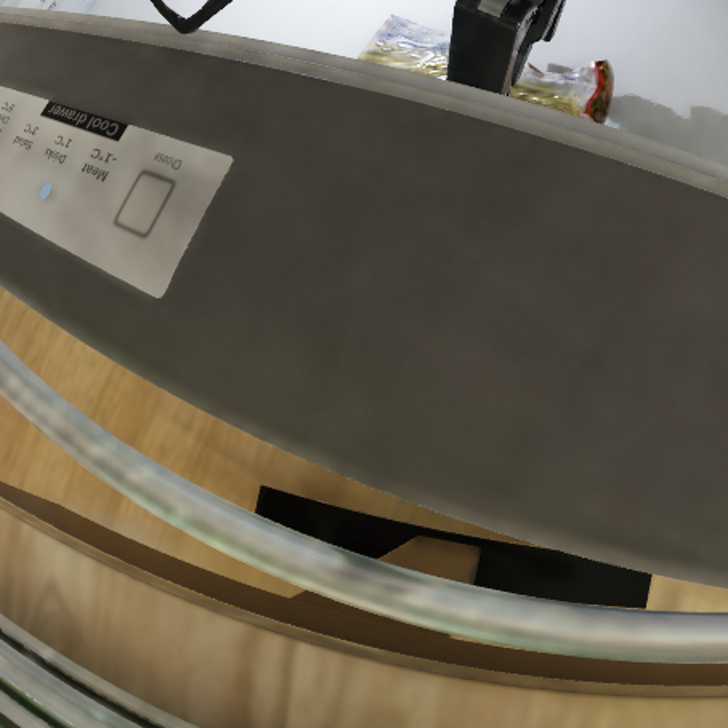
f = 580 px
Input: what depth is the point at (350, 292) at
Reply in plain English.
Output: I'd estimate 142 millimetres.
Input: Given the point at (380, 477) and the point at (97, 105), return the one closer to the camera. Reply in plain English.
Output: The point at (380, 477) is nearer.
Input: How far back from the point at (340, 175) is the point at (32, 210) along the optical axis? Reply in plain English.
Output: It's 28 millimetres farther away.
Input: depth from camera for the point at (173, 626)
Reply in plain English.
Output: Estimated at 258 millimetres.
